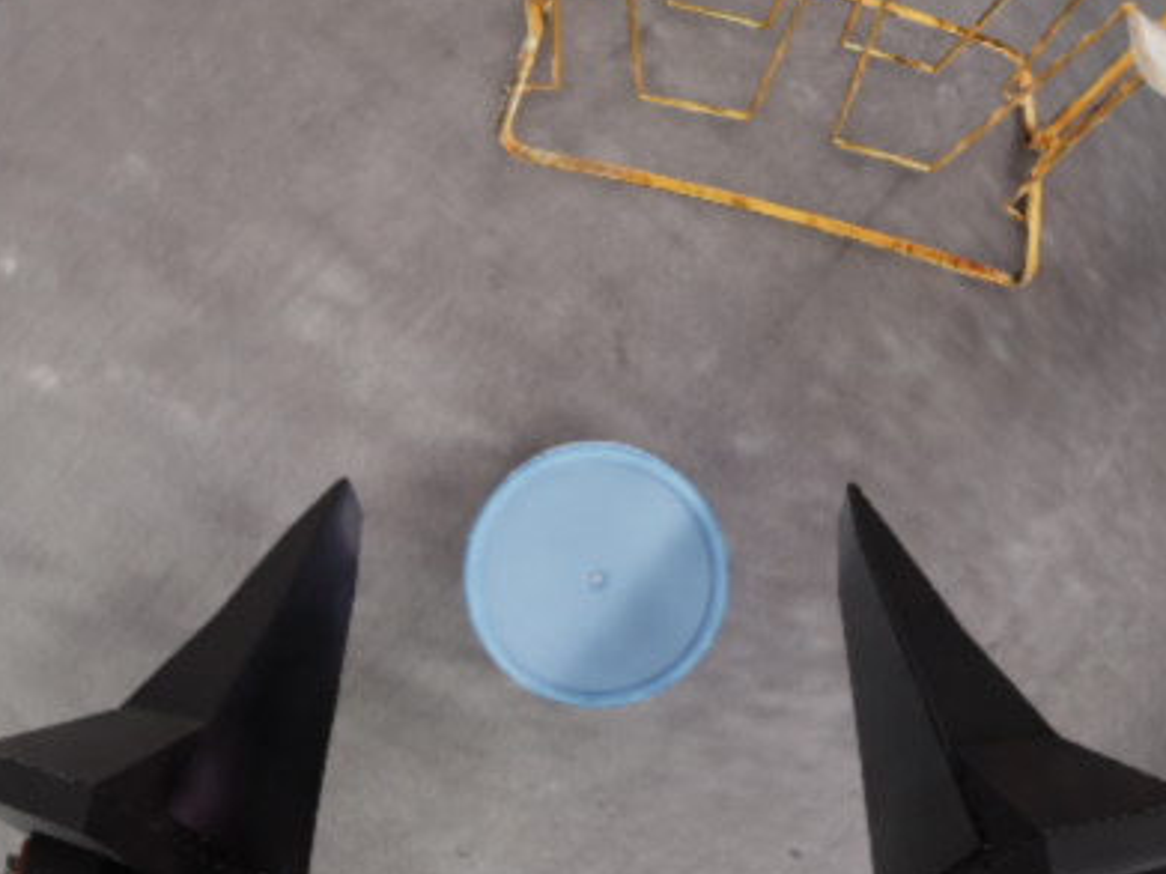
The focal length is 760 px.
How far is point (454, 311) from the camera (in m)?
0.271
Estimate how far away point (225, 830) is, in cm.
8.1
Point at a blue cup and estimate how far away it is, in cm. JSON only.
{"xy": [603, 550], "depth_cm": 15.6}
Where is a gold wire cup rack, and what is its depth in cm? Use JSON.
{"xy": [1152, 52], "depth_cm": 15.1}
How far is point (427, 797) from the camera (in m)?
0.241
